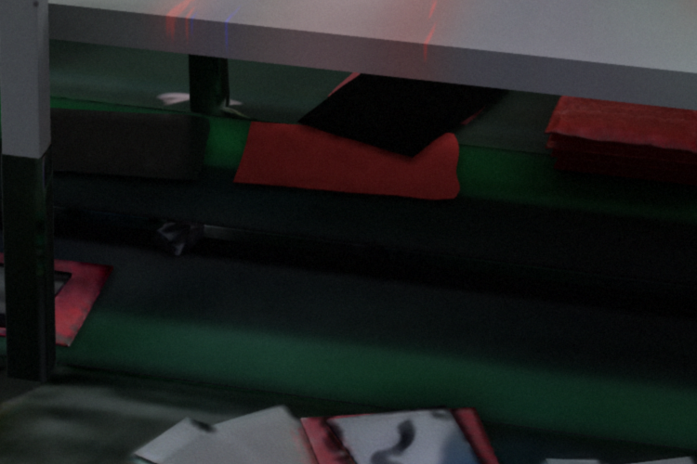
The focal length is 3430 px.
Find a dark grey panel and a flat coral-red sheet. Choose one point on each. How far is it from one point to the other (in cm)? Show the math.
Dark grey panel: pixel (100, 138), depth ≈ 451.7 cm
Flat coral-red sheet: pixel (348, 167), depth ≈ 443.9 cm
Offset in the image plane ≈ 32.6 cm
Depth offset = 451.7 − 443.9 = 7.8 cm
Distance = √(offset in the image plane² + depth offset²) = √(32.6² + 7.8²) = 33.5 cm
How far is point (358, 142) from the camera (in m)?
4.501
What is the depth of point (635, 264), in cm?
421.6
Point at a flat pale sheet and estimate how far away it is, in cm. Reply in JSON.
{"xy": [281, 463], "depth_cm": 384.1}
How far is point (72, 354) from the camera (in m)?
4.063
